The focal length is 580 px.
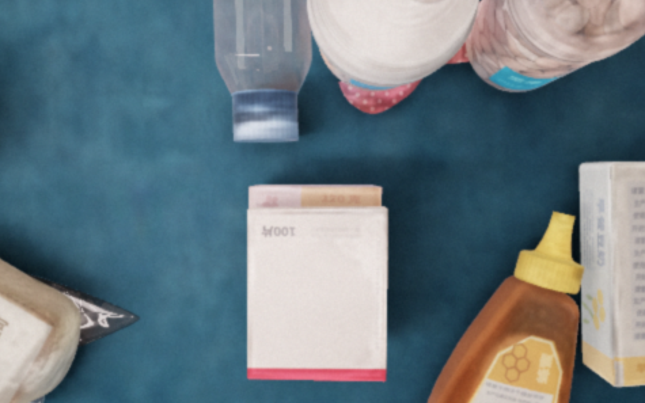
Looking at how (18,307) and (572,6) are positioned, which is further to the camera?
(18,307)

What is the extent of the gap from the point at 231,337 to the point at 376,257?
0.12m

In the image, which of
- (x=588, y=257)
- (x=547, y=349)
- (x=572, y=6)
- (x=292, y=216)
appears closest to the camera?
(x=572, y=6)

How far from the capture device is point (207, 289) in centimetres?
34.8

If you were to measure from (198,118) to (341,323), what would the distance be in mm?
151

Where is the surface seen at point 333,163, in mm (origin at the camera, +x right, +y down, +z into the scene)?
(6, -22, 343)

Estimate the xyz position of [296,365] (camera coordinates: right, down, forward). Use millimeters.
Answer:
(-12, 78, 275)

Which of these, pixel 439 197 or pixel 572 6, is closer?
pixel 572 6

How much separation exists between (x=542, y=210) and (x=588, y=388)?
110 mm

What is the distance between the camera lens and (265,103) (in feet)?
0.98

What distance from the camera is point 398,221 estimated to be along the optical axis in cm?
34.5

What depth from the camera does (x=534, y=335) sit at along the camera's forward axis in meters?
0.30

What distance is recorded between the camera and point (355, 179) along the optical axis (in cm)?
34.4

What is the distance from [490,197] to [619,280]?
8.1cm

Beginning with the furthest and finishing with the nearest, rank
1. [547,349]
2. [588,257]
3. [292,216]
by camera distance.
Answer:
[588,257] > [547,349] > [292,216]

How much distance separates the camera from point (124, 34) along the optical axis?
341mm

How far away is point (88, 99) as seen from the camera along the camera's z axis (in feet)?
1.12

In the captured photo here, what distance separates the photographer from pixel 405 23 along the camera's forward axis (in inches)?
9.02

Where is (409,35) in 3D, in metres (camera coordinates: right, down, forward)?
(0.034, -0.065, 0.231)

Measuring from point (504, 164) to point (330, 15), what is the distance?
0.16 m

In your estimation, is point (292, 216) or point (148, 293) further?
point (148, 293)

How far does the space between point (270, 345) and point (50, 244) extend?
0.16m

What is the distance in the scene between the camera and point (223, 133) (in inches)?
13.51
